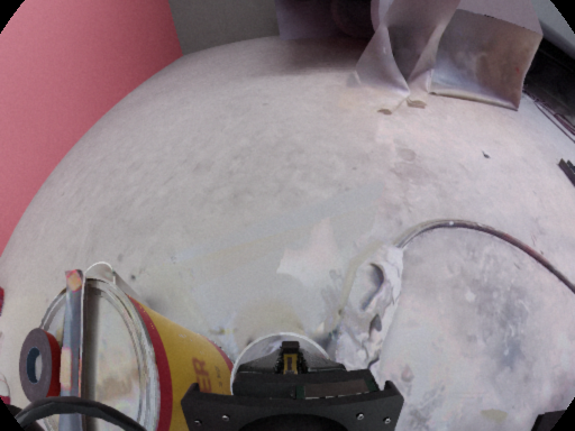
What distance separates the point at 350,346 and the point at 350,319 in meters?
0.04

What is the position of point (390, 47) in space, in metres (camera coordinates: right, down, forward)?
(0.439, -0.718, 0.755)

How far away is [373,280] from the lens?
11.11 inches

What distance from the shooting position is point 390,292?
0.28 m

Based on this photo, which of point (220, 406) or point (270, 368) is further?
point (270, 368)

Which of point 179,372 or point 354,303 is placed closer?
point 179,372

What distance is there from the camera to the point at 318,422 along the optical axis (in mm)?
69

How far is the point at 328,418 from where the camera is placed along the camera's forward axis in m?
0.07

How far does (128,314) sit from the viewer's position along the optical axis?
0.419 ft

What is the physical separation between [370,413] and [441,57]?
1.18 meters

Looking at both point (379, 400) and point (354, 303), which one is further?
point (354, 303)

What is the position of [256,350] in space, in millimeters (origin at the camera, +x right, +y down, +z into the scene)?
(-29, 127, 193)

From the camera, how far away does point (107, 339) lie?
0.389 ft

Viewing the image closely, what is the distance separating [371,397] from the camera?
0.250ft

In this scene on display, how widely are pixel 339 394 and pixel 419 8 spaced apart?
1.01m

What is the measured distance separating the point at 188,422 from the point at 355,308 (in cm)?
24.3

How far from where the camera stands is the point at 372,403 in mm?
74
